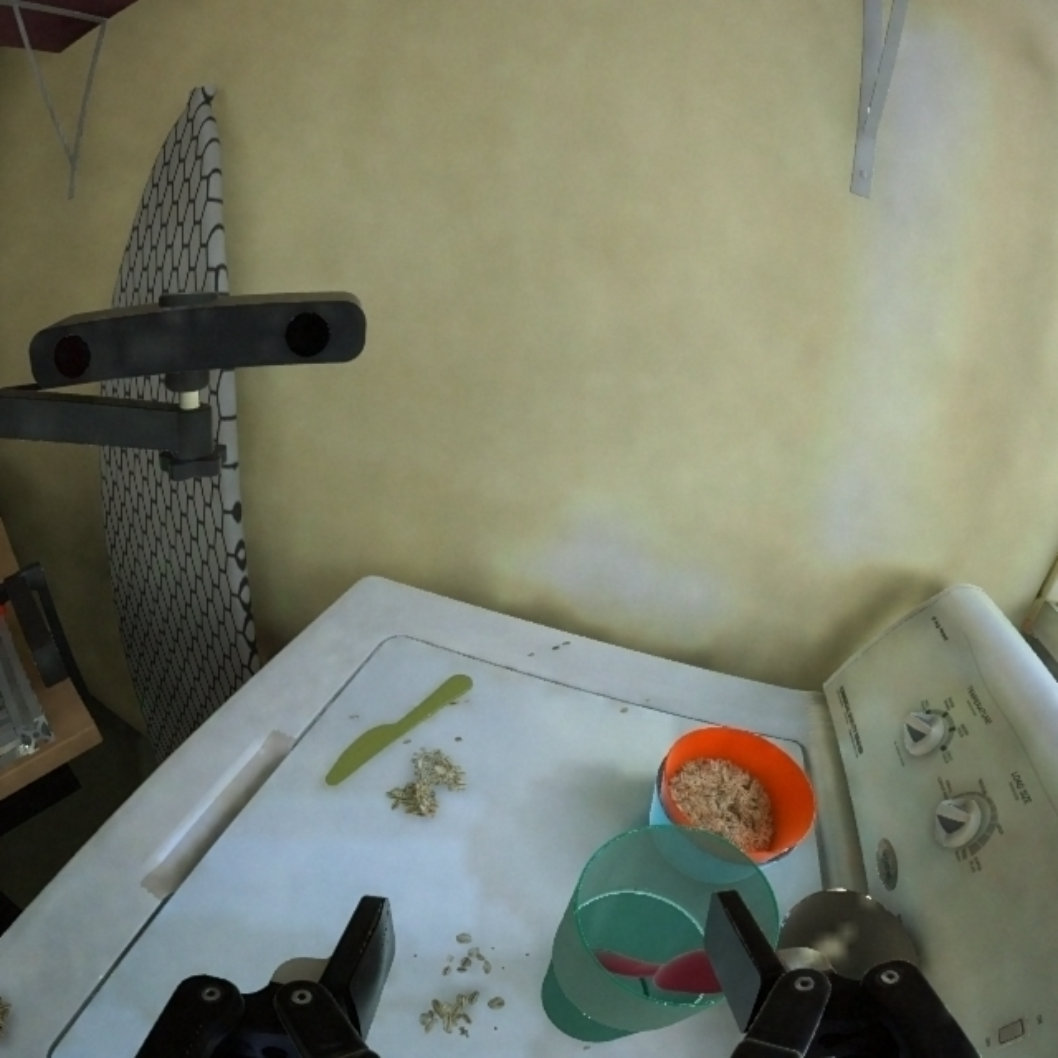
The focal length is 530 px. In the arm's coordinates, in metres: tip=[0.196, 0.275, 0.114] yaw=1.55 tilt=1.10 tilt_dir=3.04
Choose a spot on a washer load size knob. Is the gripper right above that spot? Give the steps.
Washer load size knob: pixel (957, 829)
Spot straight below the gripper: (485, 1019)
Gap right in the picture ≈ 0.306 m
Gap up in the picture ≈ 0.059 m
Picture right, in the arm's axes = (cos(yaw), sin(yaw)) = (cos(1.55), sin(1.55)) = (0.021, 1.000)
Picture up, in the arm's axes = (-sin(yaw), cos(yaw)) = (-1.000, 0.021)
Move = gap right * picture right + gap up * picture up = 0.306 * (0.021, 1.000) + 0.059 * (-1.000, 0.021) = (-0.053, 0.307) m
New position = tip + move = (0.196, 0.275) + (-0.053, 0.307) = (0.143, 0.582) m
Distance to move = sqrt((-0.053)^2 + 0.307^2) = 0.312 m
Lined up (within 0.02 m)? 0.312 >= 0.02, so no
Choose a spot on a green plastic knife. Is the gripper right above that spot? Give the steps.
Green plastic knife: pixel (445, 693)
Spot straight below the gripper: (485, 1019)
Gap right in the picture ≈ -0.051 m
Gap up in the picture ≈ 0.273 m
Picture right, in the arm's axes = (cos(yaw), sin(yaw)) = (cos(1.55), sin(1.55)) = (0.021, 1.000)
Picture up, in the arm's axes = (-sin(yaw), cos(yaw)) = (-1.000, 0.021)
Move = gap right * picture right + gap up * picture up = -0.051 * (0.021, 1.000) + 0.273 * (-1.000, 0.021) = (-0.274, -0.045) m
New position = tip + move = (0.196, 0.275) + (-0.274, -0.045) = (-0.078, 0.230) m
Distance to move = sqrt((-0.274)^2 + (-0.045)^2) = 0.278 m
Lined up (within 0.02 m)? 0.278 >= 0.02, so no
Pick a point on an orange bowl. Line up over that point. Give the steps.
Orange bowl: pixel (776, 779)
Spot straight below the gripper: (485, 1019)
Gap right in the picture ≈ 0.213 m
Gap up in the picture ≈ 0.165 m
Picture right, in the arm's axes = (cos(yaw), sin(yaw)) = (cos(1.55), sin(1.55)) = (0.021, 1.000)
Picture up, in the arm's axes = (-sin(yaw), cos(yaw)) = (-1.000, 0.021)
Move = gap right * picture right + gap up * picture up = 0.213 * (0.021, 1.000) + 0.165 * (-1.000, 0.021) = (-0.161, 0.216) m
New position = tip + move = (0.196, 0.275) + (-0.161, 0.216) = (0.035, 0.491) m
Distance to move = sqrt((-0.161)^2 + 0.216^2) = 0.269 m
Lined up before moving (within 0.02 m)? 0.269 >= 0.02, so no
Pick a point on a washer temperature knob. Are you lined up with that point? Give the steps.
Washer temperature knob: pixel (915, 731)
Spot straight below the gripper: (485, 1019)
Gap right in the picture ≈ 0.326 m
Gap up in the picture ≈ 0.161 m
Picture right, in the arm's axes = (cos(yaw), sin(yaw)) = (cos(1.55), sin(1.55)) = (0.021, 1.000)
Picture up, in the arm's axes = (-sin(yaw), cos(yaw)) = (-1.000, 0.021)
Move = gap right * picture right + gap up * picture up = 0.326 * (0.021, 1.000) + 0.161 * (-1.000, 0.021) = (-0.154, 0.329) m
New position = tip + move = (0.196, 0.275) + (-0.154, 0.329) = (0.042, 0.604) m
Distance to move = sqrt((-0.154)^2 + 0.329^2) = 0.363 m
Lined up (within 0.02 m)? 0.363 >= 0.02, so no
